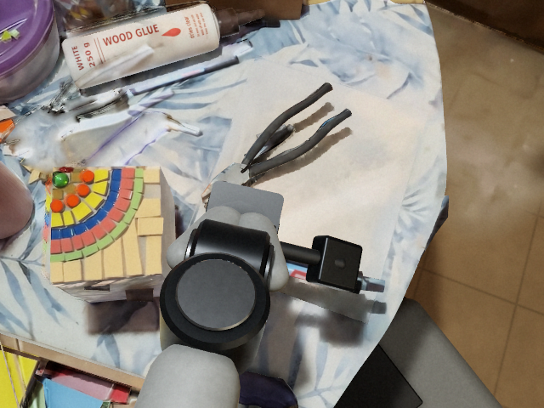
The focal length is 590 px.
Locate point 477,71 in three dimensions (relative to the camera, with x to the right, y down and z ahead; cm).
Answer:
(58.3, -37.5, 166.2)

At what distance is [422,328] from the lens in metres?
1.24

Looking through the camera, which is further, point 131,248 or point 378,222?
point 378,222

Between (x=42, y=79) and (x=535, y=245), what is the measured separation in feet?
4.21

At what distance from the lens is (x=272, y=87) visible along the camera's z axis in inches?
29.62

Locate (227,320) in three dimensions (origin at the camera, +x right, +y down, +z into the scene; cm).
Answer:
(-2.5, 6.4, 32.3)

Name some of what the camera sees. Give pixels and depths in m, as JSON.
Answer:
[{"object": "mosaic topped block", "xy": [135, 213], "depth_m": 0.530}, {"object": "yellow rectangular sheet", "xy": [22, 368], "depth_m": 0.556}, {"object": "dark grey pliers", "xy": [241, 176], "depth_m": 0.680}, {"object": "white glue bottle", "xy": [97, 52], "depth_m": 0.688}]

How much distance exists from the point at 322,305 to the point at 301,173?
0.16 m

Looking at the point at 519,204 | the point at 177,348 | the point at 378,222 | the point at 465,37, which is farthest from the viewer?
the point at 465,37

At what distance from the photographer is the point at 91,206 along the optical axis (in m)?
0.53

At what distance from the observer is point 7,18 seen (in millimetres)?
680

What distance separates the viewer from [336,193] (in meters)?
0.72

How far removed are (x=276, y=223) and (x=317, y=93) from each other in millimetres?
232

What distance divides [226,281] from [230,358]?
0.141ft

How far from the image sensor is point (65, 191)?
0.53 meters

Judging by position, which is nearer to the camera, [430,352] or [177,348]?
[177,348]

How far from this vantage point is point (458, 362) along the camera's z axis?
4.023 ft

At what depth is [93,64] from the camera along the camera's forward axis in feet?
2.26
